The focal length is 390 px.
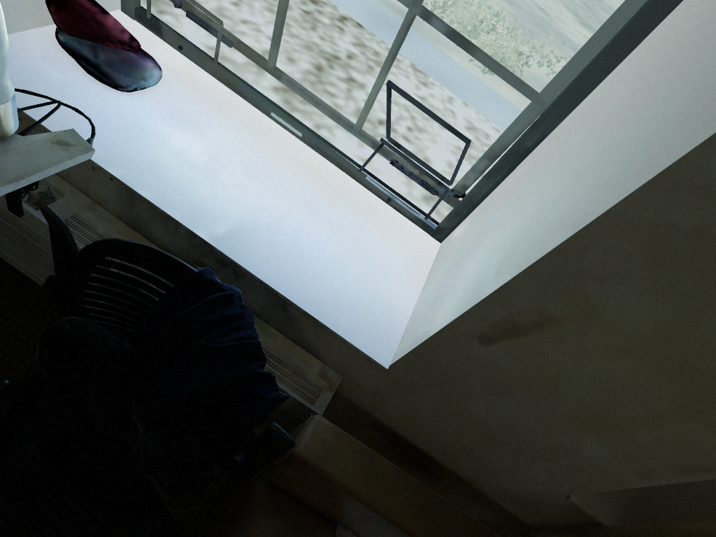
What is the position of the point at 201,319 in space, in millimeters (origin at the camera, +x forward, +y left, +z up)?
(673, 270, -87)

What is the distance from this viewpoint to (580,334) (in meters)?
0.62

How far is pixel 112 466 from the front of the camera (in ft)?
2.83

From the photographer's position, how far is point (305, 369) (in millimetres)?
998

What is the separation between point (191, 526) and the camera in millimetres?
1176

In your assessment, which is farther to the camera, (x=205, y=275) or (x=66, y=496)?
(x=66, y=496)

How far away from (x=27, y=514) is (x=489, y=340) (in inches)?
36.33

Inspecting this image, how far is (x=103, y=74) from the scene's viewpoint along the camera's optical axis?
98.1cm

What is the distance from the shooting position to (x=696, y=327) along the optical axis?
0.53 m

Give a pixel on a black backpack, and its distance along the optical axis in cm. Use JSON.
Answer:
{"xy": [186, 468], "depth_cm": 65.3}

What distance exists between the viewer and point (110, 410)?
784 millimetres

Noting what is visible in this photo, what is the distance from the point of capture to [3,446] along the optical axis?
2.527 ft

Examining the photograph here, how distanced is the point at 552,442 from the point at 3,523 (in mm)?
1071

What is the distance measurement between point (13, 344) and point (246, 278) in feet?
2.94

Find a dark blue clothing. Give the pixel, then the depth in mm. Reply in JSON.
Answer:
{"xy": [189, 324], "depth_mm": 682}

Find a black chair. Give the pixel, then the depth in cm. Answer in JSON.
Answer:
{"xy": [63, 252], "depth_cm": 71.5}

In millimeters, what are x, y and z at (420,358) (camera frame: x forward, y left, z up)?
(837, -134, -192)

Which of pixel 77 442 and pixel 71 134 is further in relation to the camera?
pixel 77 442

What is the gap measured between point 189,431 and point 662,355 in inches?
30.31

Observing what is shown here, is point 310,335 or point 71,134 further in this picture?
point 310,335
